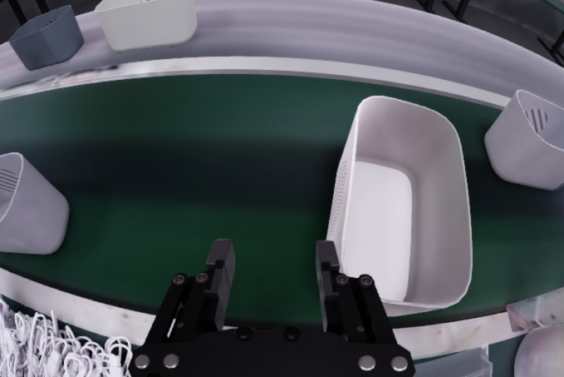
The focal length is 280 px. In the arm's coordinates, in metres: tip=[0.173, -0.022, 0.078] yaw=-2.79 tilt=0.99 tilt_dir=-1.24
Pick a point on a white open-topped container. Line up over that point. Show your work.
White open-topped container: at (425, 233)
Spot straight below the gripper: (275, 293)
Error right in the picture ≈ 0.171 m
Error up in the picture ≈ 0.057 m
Picture right, in the arm's axes = (cos(yaw), sin(yaw)) = (cos(-2.79), sin(-2.79)) = (-0.939, -0.344)
Picture up, in the arm's axes = (-sin(yaw), cos(yaw)) = (0.344, -0.939)
Move = error right × picture right + error up × picture up = 0.171 × (-0.939, -0.344) + 0.057 × (0.344, -0.939) = (-0.141, -0.112) m
Target = tip + move = (0.173, -0.022) + (-0.141, -0.112) = (0.032, -0.134) m
Length of the move = √((-0.141)² + (-0.112)²) = 0.180 m
Already lined up (within 0.02 m)? 0.180 ≥ 0.02, so no
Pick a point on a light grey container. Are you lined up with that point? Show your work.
Light grey container: at (527, 157)
Spot straight below the gripper: (275, 293)
Error right in the picture ≈ 0.365 m
Error up in the picture ≈ 0.147 m
Picture right, in the arm's axes = (cos(yaw), sin(yaw)) = (cos(-2.79), sin(-2.79)) = (-0.939, -0.344)
Picture up, in the arm's axes = (-sin(yaw), cos(yaw)) = (0.344, -0.939)
Move = error right × picture right + error up × picture up = 0.365 × (-0.939, -0.344) + 0.147 × (0.344, -0.939) = (-0.292, -0.264) m
Target = tip + move = (0.173, -0.022) + (-0.292, -0.264) = (-0.119, -0.286) m
Length of the move = √((-0.292)² + (-0.264)²) = 0.394 m
Lined up (within 0.02 m)? 0.394 ≥ 0.02, so no
